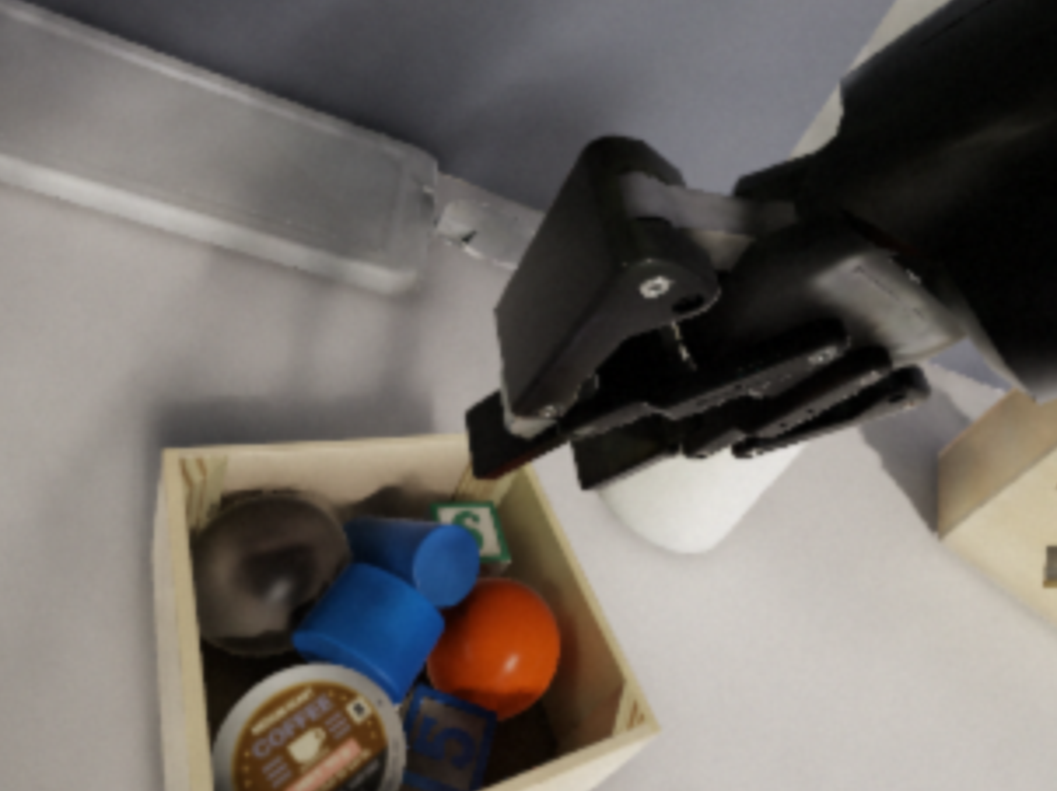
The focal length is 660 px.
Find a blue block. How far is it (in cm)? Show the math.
Location: (379, 621)
Endpoints: (318, 600), (423, 661)
Size in the image = sqrt((423 - 318)**2 + (661 - 600)**2) = 121 px
Physical size ~ 3.8 cm
Distance = focal length * physical size / size in the image = 660 * 3.8 / 121 = 20.7 cm
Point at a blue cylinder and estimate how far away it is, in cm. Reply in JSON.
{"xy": [407, 547], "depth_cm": 22.8}
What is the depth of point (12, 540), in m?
0.231
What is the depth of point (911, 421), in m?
0.632
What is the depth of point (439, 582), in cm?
22.8
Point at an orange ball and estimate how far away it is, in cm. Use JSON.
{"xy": [491, 663], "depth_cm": 22.2}
